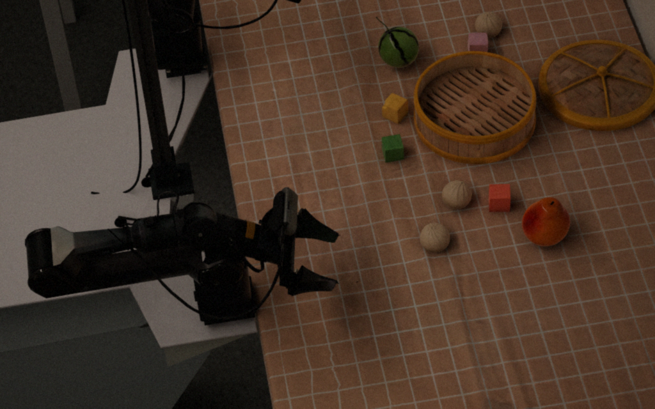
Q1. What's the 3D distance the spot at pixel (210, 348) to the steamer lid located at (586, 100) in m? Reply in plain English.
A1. roughly 0.8m

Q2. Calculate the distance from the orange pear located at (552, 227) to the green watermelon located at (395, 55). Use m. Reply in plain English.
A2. It comes to 0.5m.

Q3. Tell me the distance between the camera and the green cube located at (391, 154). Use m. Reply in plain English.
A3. It's roughly 3.2m from the lens.

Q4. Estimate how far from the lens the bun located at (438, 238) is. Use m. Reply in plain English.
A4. Estimated at 3.1m.

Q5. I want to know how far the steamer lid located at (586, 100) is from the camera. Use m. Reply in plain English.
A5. Approximately 3.3m.

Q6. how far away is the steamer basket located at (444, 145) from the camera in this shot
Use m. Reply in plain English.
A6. 3.2m.

